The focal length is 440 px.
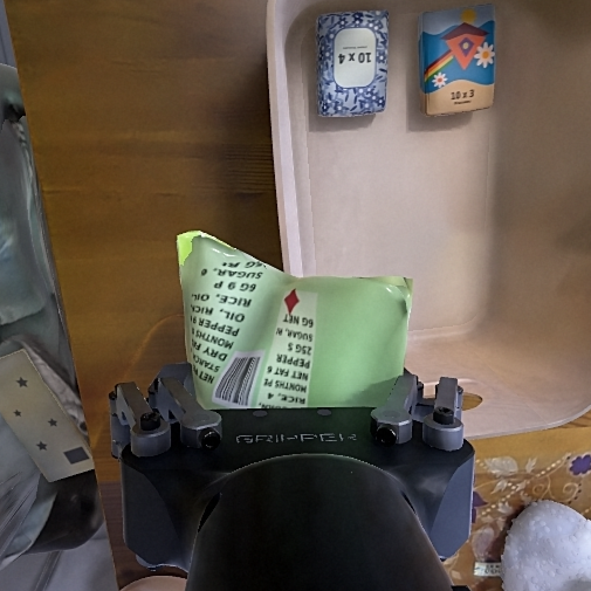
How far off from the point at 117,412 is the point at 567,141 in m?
0.318

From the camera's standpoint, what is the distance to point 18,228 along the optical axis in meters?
0.432

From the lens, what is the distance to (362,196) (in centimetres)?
35.5

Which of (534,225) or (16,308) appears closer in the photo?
(534,225)

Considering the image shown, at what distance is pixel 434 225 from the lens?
37.0 centimetres

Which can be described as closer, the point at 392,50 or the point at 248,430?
the point at 248,430

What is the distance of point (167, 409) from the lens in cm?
14.0

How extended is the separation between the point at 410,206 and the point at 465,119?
0.250 ft

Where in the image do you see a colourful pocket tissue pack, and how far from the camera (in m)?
(454, 59), 0.303 m

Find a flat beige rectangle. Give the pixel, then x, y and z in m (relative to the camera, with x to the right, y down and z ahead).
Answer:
(50, 423), at (-0.256, 0.133, 0.451)

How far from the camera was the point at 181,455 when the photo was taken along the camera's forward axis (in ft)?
0.367

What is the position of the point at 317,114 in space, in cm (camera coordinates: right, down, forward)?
(1.6, -13.6, 32.3)

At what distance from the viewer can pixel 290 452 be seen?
0.377ft

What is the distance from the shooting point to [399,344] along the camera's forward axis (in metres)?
0.147

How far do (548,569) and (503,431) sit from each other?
0.258 meters

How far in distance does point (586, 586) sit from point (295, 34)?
540 mm

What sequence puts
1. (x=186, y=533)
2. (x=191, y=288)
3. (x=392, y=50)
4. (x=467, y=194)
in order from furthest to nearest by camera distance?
1. (x=467, y=194)
2. (x=392, y=50)
3. (x=191, y=288)
4. (x=186, y=533)

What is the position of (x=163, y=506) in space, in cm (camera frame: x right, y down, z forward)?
(-3.0, 4.8, 10.1)

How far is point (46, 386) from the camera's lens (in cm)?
43.6
